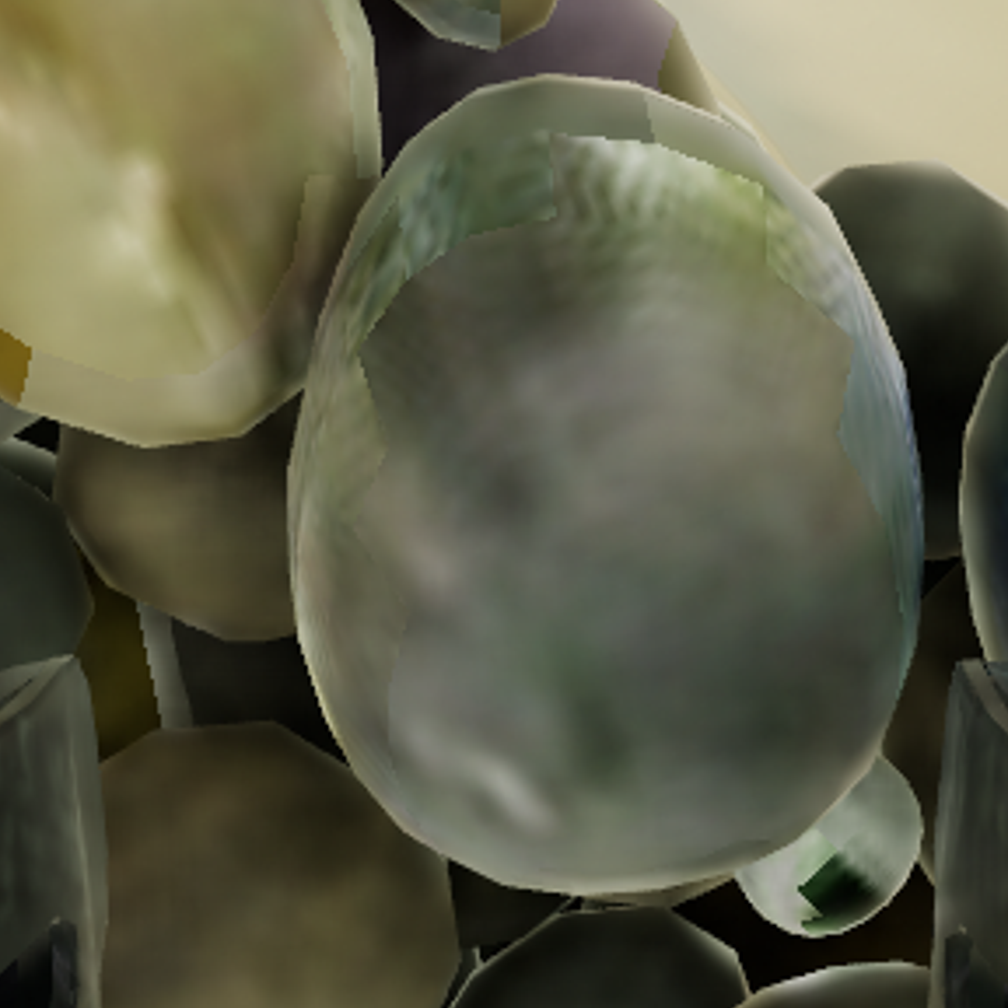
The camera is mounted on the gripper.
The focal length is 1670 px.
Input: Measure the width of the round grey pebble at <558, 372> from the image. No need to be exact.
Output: Looks like 0.03 metres.
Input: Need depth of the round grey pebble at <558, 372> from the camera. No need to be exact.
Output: I'd estimate 0.07 metres.
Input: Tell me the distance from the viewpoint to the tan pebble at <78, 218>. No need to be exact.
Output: Roughly 0.08 metres.
